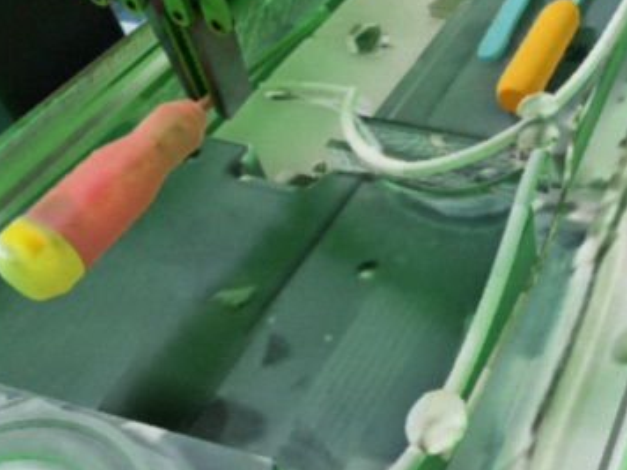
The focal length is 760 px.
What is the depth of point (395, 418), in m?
0.270
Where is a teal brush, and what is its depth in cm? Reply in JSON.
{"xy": [504, 20], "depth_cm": 46.6}
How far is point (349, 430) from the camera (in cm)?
26.9
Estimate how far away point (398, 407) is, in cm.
27.3
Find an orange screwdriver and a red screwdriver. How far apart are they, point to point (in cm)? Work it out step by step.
Orange screwdriver: pixel (532, 66), depth: about 40.4 cm
Red screwdriver: pixel (29, 245), depth: about 26.6 cm
Gap across the image: about 21.5 cm
Depth gap = 40.4 - 26.6 = 13.8 cm
Distance = sqrt(gap across the image^2 + depth gap^2) = sqrt(21.5^2 + 13.8^2) = 25.5 cm
